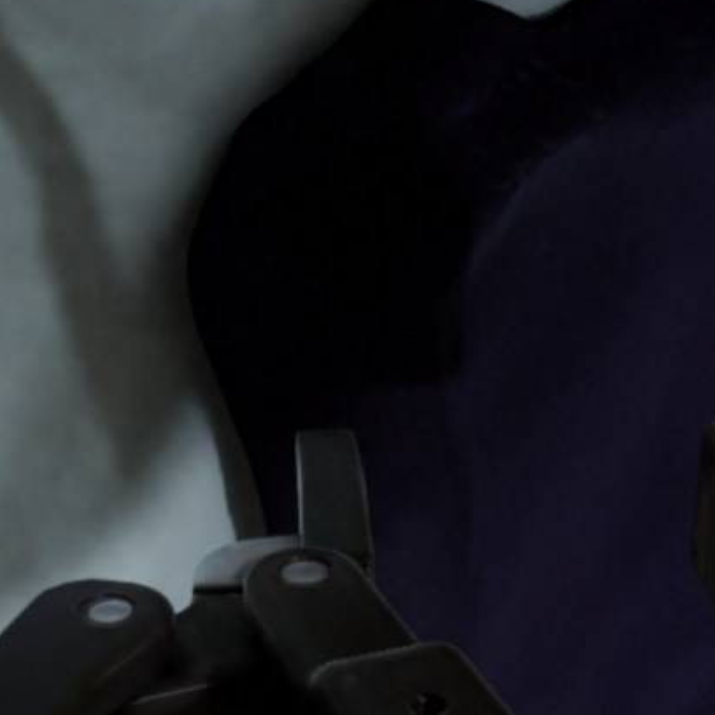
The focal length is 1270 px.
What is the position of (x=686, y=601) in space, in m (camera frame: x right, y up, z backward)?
(0.076, -0.057, -0.293)

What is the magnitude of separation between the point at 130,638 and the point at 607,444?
0.157 meters

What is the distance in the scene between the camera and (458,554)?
0.224 meters

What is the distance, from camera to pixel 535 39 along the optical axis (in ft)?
0.739

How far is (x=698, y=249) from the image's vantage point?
0.820 ft

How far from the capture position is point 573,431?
0.796ft

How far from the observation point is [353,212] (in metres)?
0.205

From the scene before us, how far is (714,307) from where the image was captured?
0.267 metres

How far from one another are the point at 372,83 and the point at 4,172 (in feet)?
0.192

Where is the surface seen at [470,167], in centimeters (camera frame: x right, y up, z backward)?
(1.9, 3.1, -21.2)

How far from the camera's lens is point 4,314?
195 mm

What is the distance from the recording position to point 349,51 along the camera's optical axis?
207 mm

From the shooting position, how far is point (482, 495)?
22.6 centimetres

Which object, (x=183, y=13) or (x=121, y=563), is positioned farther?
(x=121, y=563)

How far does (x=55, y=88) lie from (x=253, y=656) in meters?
0.106

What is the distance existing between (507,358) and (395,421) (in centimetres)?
3.2

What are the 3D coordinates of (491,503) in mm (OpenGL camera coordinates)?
(24, -26, -229)

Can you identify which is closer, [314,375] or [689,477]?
[314,375]

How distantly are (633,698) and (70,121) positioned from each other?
0.184m

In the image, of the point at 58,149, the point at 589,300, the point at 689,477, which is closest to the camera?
the point at 58,149

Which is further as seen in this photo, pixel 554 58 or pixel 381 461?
pixel 554 58

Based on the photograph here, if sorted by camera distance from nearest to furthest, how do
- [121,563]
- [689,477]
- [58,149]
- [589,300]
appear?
[58,149], [121,563], [589,300], [689,477]

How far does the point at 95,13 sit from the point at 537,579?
13.6 cm
